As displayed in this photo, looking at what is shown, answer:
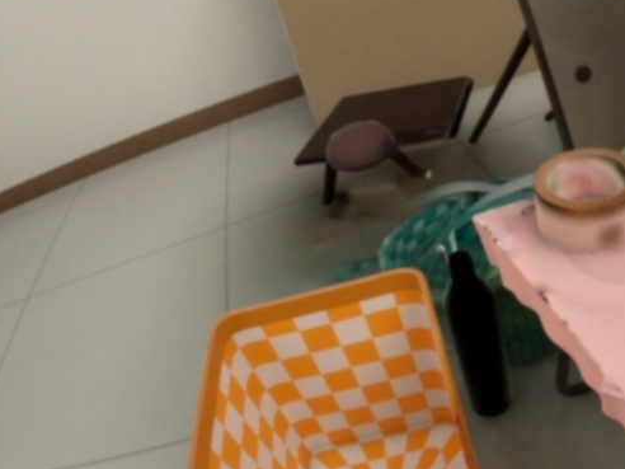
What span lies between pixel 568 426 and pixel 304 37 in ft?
3.648

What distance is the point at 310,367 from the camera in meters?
0.633

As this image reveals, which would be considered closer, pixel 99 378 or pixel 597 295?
pixel 597 295

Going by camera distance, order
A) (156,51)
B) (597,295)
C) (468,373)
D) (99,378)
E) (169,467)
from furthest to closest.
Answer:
1. (156,51)
2. (99,378)
3. (169,467)
4. (468,373)
5. (597,295)

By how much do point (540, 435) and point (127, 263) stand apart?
1036mm

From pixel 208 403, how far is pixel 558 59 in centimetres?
64.3

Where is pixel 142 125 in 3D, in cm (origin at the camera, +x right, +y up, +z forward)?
(-62.1, 37.8, 189.4)

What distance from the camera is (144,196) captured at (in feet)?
5.330

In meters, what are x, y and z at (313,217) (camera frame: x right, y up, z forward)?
(0.001, 0.037, 1.215)

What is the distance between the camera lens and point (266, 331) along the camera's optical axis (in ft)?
1.977

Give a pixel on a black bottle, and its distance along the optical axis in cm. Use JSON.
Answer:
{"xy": [484, 357], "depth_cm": 59.8}

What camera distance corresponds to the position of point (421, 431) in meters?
0.689

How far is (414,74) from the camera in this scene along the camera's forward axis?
56.62 inches

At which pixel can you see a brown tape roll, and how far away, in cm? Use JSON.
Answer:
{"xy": [577, 231], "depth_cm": 42.3}

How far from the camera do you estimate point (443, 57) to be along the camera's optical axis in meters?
1.421

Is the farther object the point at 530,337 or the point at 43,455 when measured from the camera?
the point at 43,455

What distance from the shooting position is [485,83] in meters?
1.476

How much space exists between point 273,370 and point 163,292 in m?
0.599

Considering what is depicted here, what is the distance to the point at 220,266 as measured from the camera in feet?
3.866
